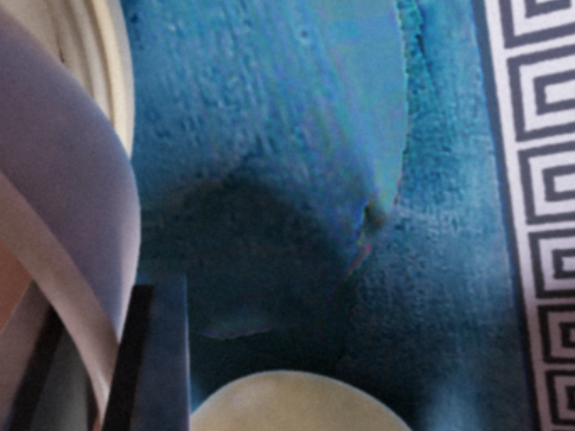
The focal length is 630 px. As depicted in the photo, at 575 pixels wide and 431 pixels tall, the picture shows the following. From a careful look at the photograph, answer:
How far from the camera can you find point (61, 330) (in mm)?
73

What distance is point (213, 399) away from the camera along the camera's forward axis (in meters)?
0.216

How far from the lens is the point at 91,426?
89 mm

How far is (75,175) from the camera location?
9.3 centimetres

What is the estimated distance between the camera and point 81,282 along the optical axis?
0.238 ft

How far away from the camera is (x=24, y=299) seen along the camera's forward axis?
0.078 metres

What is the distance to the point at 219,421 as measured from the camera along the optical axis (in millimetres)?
191

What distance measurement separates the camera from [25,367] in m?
0.068

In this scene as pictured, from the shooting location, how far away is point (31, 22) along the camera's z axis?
0.180 meters
